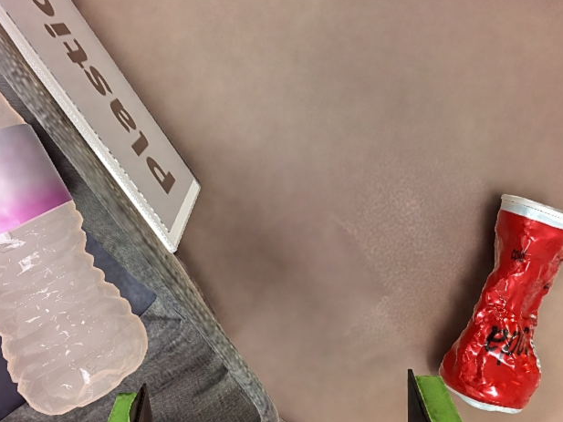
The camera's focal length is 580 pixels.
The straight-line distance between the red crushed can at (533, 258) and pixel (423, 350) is 91 millimeters.
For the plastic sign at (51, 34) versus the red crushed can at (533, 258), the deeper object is the red crushed can.
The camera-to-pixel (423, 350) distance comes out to 370 millimeters.
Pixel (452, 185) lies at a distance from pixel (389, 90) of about 73 millimeters.
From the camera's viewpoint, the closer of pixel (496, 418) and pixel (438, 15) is pixel (438, 15).
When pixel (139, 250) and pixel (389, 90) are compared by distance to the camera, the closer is pixel (139, 250).
